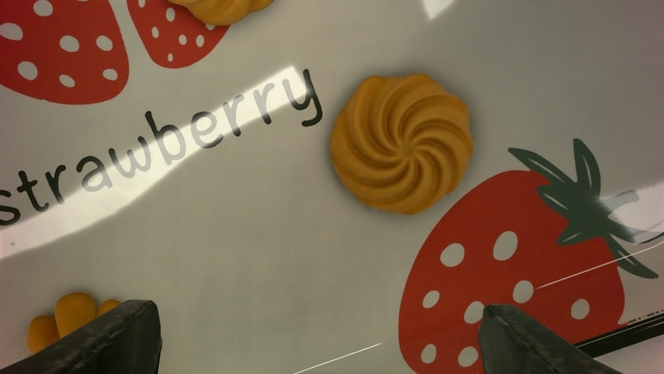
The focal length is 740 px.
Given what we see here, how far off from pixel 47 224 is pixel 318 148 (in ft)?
0.29

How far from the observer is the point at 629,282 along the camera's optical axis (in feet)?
0.75

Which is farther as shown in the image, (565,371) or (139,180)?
(139,180)

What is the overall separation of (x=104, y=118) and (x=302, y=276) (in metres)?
0.08

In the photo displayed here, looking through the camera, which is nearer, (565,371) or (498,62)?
(565,371)

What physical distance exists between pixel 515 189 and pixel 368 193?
0.155 feet

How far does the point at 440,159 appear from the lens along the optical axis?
8.26 inches

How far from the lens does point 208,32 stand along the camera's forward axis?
22.1 centimetres

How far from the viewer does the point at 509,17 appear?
0.22 metres

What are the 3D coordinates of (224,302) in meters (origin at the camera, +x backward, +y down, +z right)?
(-0.236, 0.037, -0.034)

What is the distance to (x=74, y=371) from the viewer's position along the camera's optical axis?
108 mm

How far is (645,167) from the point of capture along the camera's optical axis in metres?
0.23

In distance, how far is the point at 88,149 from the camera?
22.8cm

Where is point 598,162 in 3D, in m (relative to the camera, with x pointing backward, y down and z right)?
(-0.227, -0.008, 0.082)

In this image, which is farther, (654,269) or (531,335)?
(654,269)

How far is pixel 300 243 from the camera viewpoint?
0.23 metres

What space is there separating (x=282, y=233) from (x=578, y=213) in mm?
92

